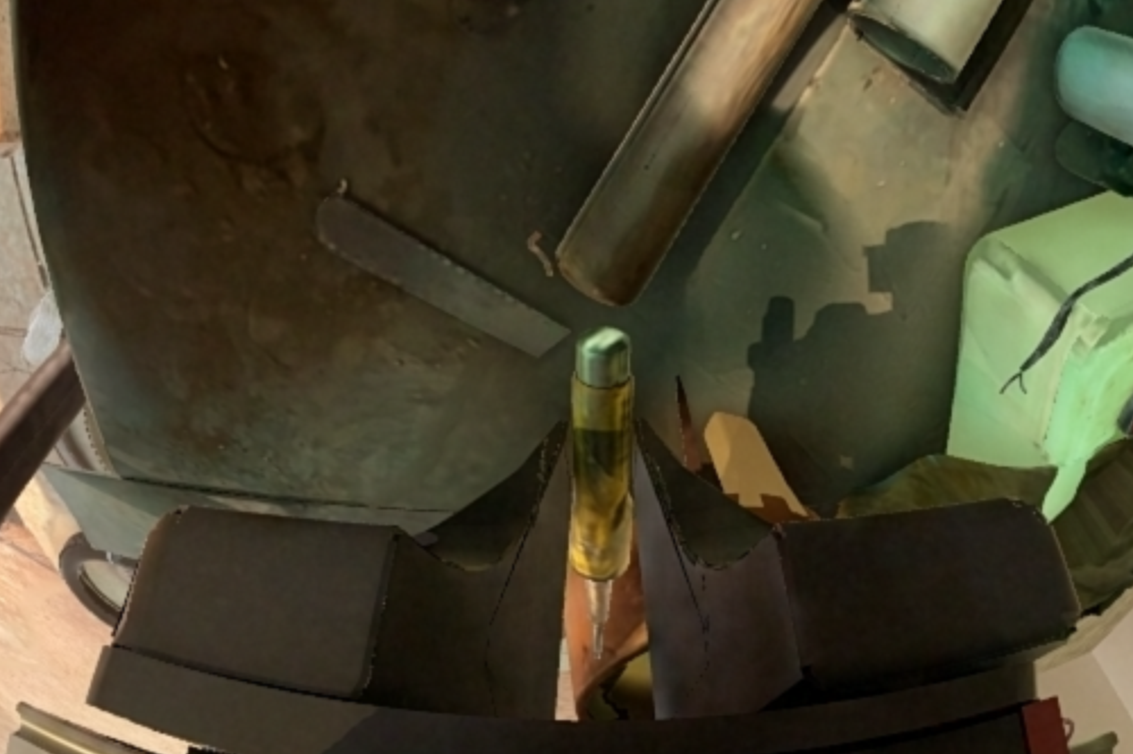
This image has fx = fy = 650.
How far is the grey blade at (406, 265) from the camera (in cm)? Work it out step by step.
Physical size ~ 11.3 cm
Endpoints: (317, 212), (548, 349)
Apparent size = sqrt((548 - 317)**2 + (349 - 212)**2) = 269 px
Distance from the camera = focal length * physical size / apparent size = 650 * 11.3 / 269 = 27.3 cm
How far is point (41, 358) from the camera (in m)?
1.072
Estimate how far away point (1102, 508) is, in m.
0.224
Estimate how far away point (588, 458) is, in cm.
14.0
